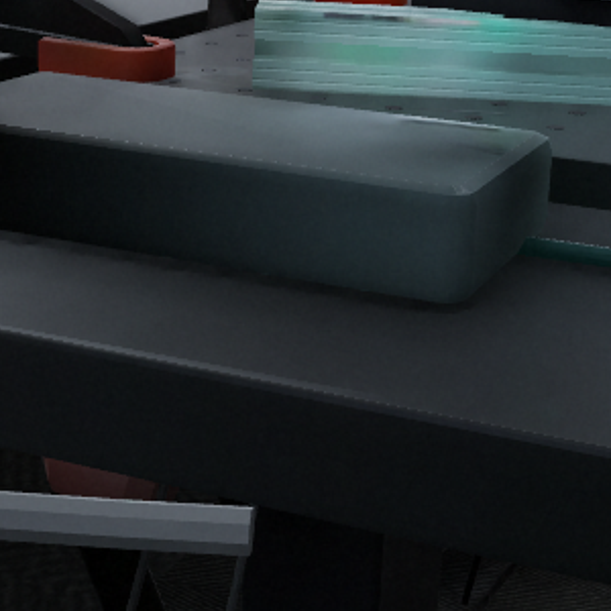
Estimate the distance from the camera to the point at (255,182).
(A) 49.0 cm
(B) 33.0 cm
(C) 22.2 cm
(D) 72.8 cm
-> B
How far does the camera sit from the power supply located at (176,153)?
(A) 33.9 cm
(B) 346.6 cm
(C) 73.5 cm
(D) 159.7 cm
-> A
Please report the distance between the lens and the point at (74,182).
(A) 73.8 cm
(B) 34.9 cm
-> B
